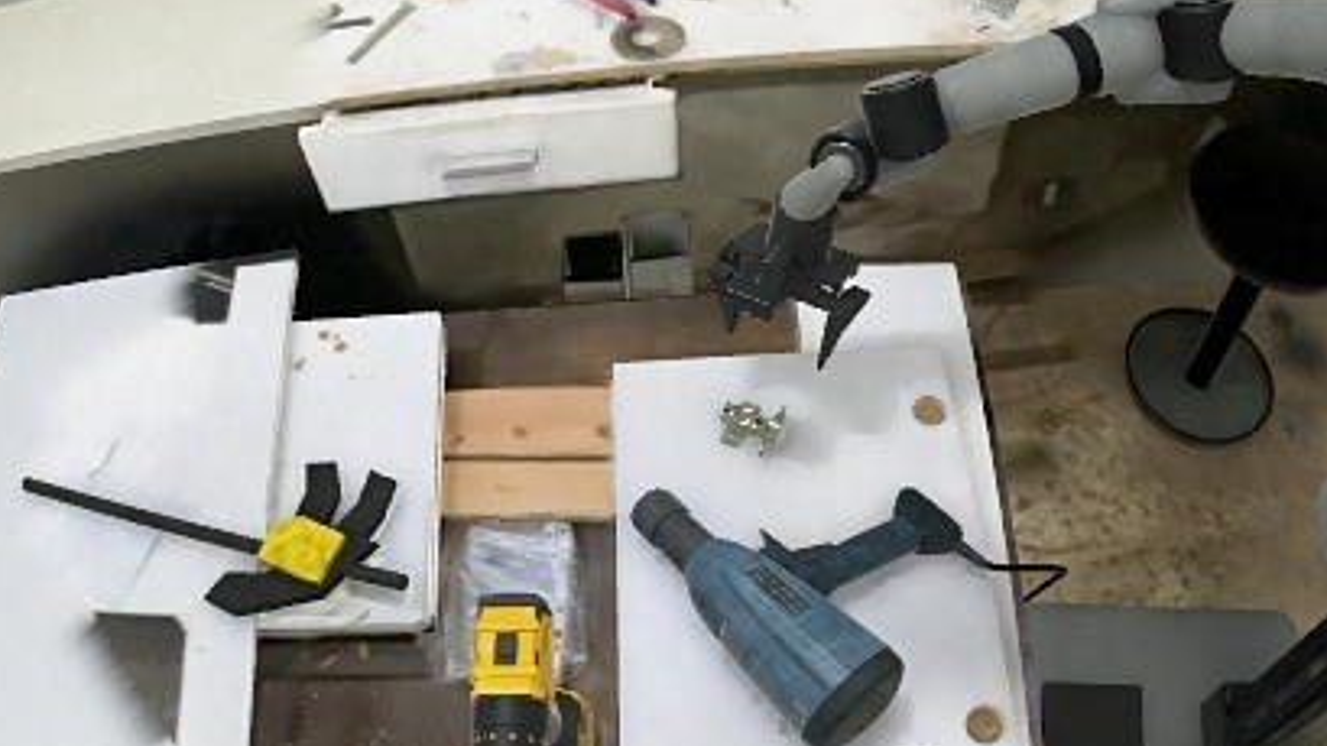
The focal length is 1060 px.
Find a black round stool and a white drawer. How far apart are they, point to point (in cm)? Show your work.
Black round stool: pixel (1305, 202), depth ≈ 135.0 cm
White drawer: pixel (491, 147), depth ≈ 115.7 cm
Difference across the image ≈ 124.2 cm
Depth difference = 135.0 - 115.7 = 19.3 cm
Straight-line distance = √(difference across the image² + depth difference²) = √(124.2² + 19.3²) = 125.7 cm
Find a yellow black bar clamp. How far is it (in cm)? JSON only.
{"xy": [309, 572], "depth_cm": 89.6}
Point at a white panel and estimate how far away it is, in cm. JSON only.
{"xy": [377, 361], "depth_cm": 108.0}
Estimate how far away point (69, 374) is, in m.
1.112
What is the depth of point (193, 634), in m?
0.897
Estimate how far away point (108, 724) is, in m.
0.850
